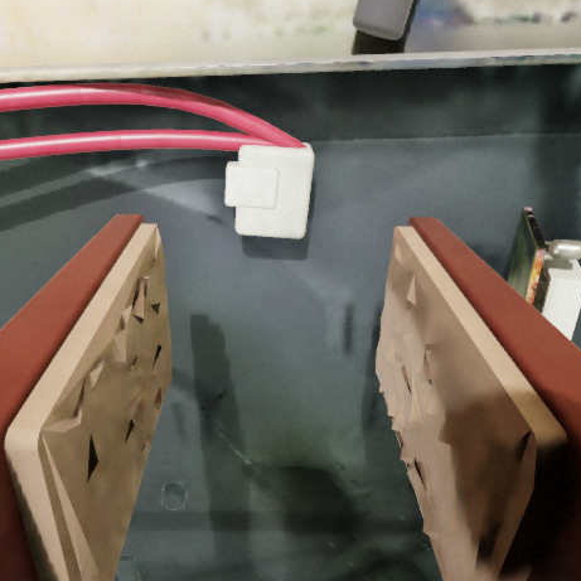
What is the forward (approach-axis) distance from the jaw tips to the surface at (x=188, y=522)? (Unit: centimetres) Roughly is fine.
3 centimetres
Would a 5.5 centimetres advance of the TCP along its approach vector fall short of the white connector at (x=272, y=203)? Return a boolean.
False
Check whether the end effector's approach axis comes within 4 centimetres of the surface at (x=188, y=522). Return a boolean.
False
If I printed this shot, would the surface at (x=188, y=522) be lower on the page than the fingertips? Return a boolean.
True
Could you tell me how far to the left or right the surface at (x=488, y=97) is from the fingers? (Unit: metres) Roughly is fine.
0.04 metres right
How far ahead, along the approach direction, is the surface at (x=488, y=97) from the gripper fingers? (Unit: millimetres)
31 millimetres
